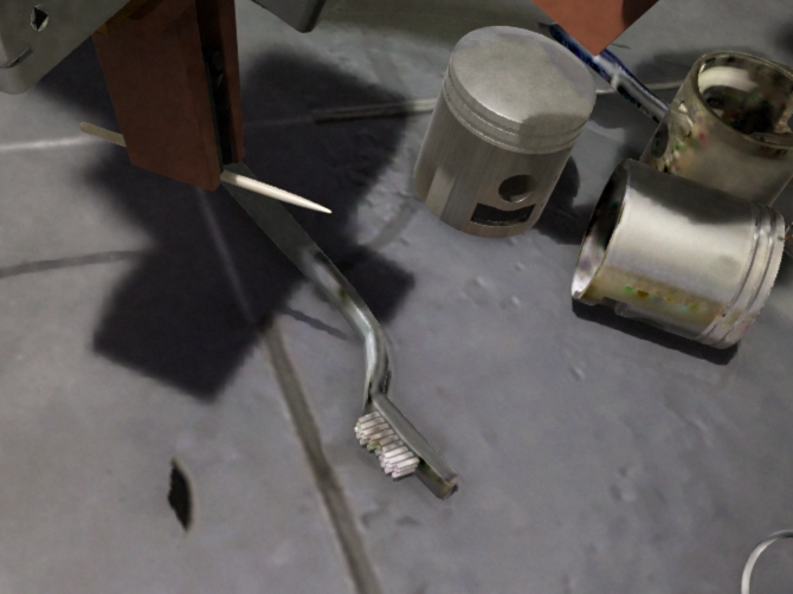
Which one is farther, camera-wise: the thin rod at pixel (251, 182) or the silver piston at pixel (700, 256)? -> the silver piston
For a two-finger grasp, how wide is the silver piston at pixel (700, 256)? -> 57 mm
